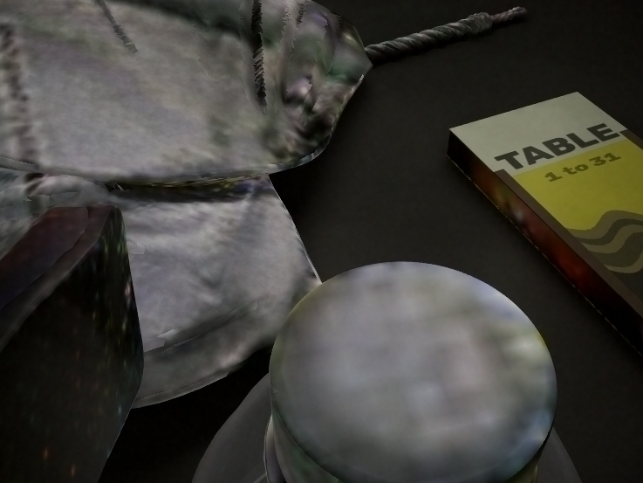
Operator: In this picture, how far from the camera is the twisted cord at (413, 40) in m? Reply in plain English.
Robot: From the viewpoint of this photo, the twisted cord at (413, 40) is 0.492 metres away.
Operator: The spot at pixel (600, 78) vs the spot at pixel (153, 198), which is nearer the lens? Reply in plain English.
Robot: The spot at pixel (600, 78) and the spot at pixel (153, 198) differ in depth, and the closer of them is the spot at pixel (153, 198).
Operator: Distance from camera: which is greater, the spot at pixel (576, 22) or the spot at pixel (252, 247)? Reply in plain English.
Robot: Between the spot at pixel (252, 247) and the spot at pixel (576, 22), the one that lies farther from the camera is the spot at pixel (576, 22).
Operator: What's the z-distance of the spot at pixel (534, 174) from the camera in m? Reply in plain English.
Robot: The camera is separated from the spot at pixel (534, 174) by 0.369 metres.
Operator: Along the viewing direction, how far away is the spot at pixel (196, 353) in m? Reply in plain English.
Robot: The camera sees the spot at pixel (196, 353) at a depth of 0.272 metres.
Operator: what is distance of the spot at pixel (341, 414) to the camera
[m] Reply in plain English.
Robot: The z-distance from the camera to the spot at pixel (341, 414) is 0.067 metres.
Operator: Any idea how far the spot at pixel (534, 174) is from the twisted cord at (413, 40) in m? Reply in plain English.
Robot: The distance of the spot at pixel (534, 174) from the twisted cord at (413, 40) is about 0.169 metres.
